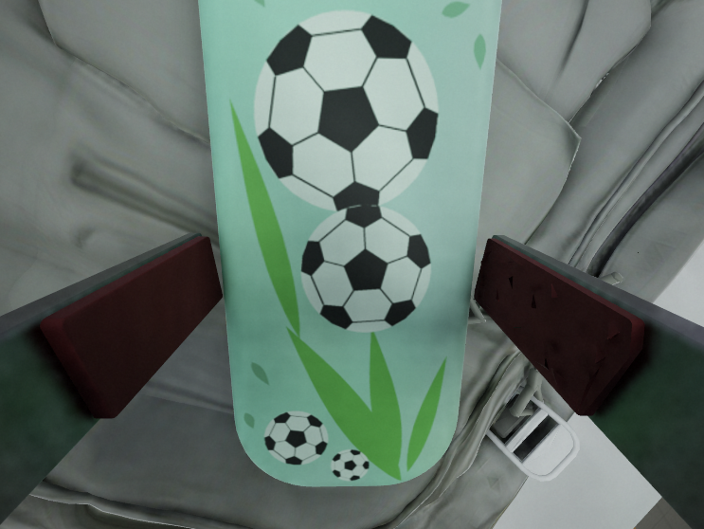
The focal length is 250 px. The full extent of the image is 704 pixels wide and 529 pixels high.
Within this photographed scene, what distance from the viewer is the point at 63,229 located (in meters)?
0.097

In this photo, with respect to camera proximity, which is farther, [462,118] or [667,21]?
[667,21]

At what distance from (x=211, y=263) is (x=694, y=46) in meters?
0.220

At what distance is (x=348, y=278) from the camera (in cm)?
7.3

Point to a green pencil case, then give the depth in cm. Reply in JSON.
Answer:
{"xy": [290, 89], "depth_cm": 6.4}

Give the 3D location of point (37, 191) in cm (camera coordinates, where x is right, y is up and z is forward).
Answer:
(-11.6, 2.7, 9.2)

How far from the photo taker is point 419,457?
0.085 meters

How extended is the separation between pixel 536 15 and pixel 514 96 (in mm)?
35

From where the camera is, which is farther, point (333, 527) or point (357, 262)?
point (333, 527)

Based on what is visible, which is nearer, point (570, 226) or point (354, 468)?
point (354, 468)

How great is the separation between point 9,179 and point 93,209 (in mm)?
24

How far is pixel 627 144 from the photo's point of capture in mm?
119

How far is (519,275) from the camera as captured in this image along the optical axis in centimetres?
6.1

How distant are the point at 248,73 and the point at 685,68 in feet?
0.616

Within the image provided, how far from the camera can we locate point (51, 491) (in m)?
0.086

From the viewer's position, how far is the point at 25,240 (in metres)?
0.097

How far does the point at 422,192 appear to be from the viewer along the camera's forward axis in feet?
0.227

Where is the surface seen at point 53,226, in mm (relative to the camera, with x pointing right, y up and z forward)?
(-116, 15, 97)
